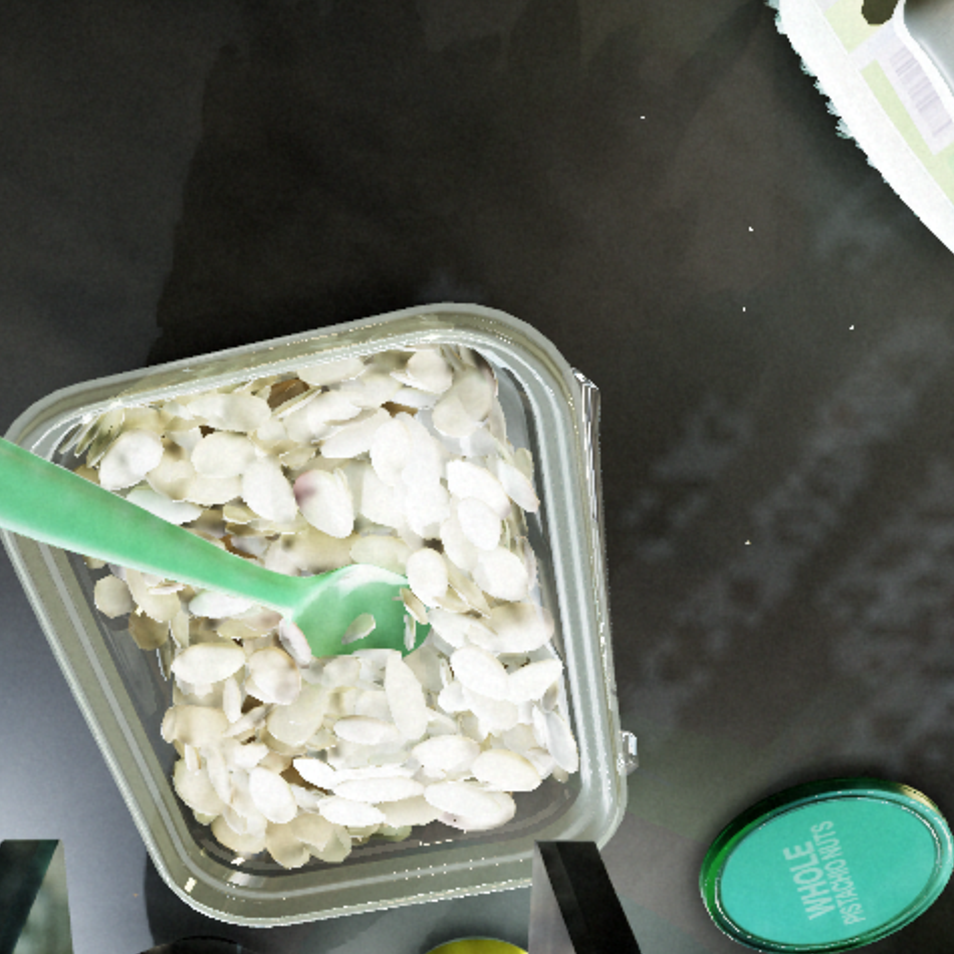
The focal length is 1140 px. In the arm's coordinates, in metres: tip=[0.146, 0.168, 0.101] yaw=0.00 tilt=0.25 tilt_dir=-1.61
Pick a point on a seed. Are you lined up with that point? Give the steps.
Seed: pixel (135, 454)
Spot straight below the gripper: (319, 385)
Error right in the picture ~ -0.047 m
Error up in the picture ~ -0.016 m
Picture right, in the arm's axes = (cos(yaw), sin(yaw)) = (cos(0.00), sin(0.00)) = (1.000, 0.000)
Picture up, in the arm's axes = (-sin(yaw), cos(yaw)) = (0.000, 1.000)
Move = error right * picture right + error up * picture up = -0.047 * (1.000, 0.000) + (-0.016) * (0.000, 1.000) = (-0.047, -0.016) m
New position = tip + move = (0.146, 0.168) + (-0.047, -0.016) = (0.099, 0.152) m
Distance to move = sqrt((-0.047)**2 + (-0.016)**2) = 0.050 m
Lined up (within 0.02 m)? 0.050 >= 0.02, so no
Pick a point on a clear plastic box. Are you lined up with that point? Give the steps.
Clear plastic box: pixel (125, 736)
Spot straight below the gripper: (319, 385)
Error right in the picture ~ -0.055 m
Error up in the picture ~ -0.095 m
Picture right, in the arm's axes = (cos(yaw), sin(yaw)) = (cos(0.00), sin(0.00)) = (1.000, 0.000)
Picture up, in the arm's axes = (-sin(yaw), cos(yaw)) = (0.000, 1.000)
Move = error right * picture right + error up * picture up = -0.055 * (1.000, 0.000) + (-0.095) * (0.000, 1.000) = (-0.055, -0.095) m
New position = tip + move = (0.146, 0.168) + (-0.055, -0.095) = (0.091, 0.073) m
Distance to move = sqrt((-0.055)**2 + (-0.095)**2) = 0.110 m
Lined up (within 0.02 m)? 0.110 >= 0.02, so no
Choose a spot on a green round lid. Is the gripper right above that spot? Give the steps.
Green round lid: pixel (894, 842)
Spot straight below the gripper: (319, 385)
Error right in the picture ~ 0.213 m
Error up in the picture ~ -0.192 m
Picture right, in the arm's axes = (cos(yaw), sin(yaw)) = (cos(0.00), sin(0.00)) = (1.000, 0.000)
Picture up, in the arm's axes = (-sin(yaw), cos(yaw)) = (0.000, 1.000)
Move = error right * picture right + error up * picture up = 0.213 * (1.000, 0.000) + (-0.192) * (0.000, 1.000) = (0.213, -0.192) m
New position = tip + move = (0.146, 0.168) + (0.213, -0.192) = (0.359, -0.024) m
Distance to move = sqrt(0.213**2 + (-0.192)**2) = 0.287 m
Lined up (within 0.02 m)? 0.287 >= 0.02, so no
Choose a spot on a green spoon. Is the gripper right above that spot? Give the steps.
Green spoon: pixel (326, 609)
Spot straight below the gripper: (319, 385)
Error right in the picture ~ 0.002 m
Error up in the picture ~ -0.069 m
Picture right, in the arm's axes = (cos(yaw), sin(yaw)) = (cos(0.00), sin(0.00)) = (1.000, 0.000)
Picture up, in the arm's axes = (-sin(yaw), cos(yaw)) = (0.000, 1.000)
Move = error right * picture right + error up * picture up = 0.002 * (1.000, 0.000) + (-0.069) * (0.000, 1.000) = (0.002, -0.069) m
New position = tip + move = (0.146, 0.168) + (0.002, -0.069) = (0.148, 0.099) m
Distance to move = sqrt(0.002**2 + (-0.069)**2) = 0.069 m
Lined up (within 0.02 m)? 0.069 >= 0.02, so no
